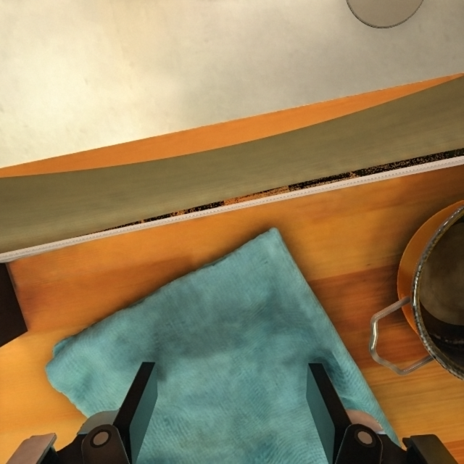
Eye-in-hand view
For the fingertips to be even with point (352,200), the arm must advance 1.6 cm.
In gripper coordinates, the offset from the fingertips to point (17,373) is 13.0 cm to the left, 1.4 cm down and 1.3 cm forward.
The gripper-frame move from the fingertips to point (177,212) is 3.0 cm to the left, 8.4 cm up and 1.7 cm forward.
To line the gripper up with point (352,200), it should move 6.6 cm to the right and 9.0 cm up.
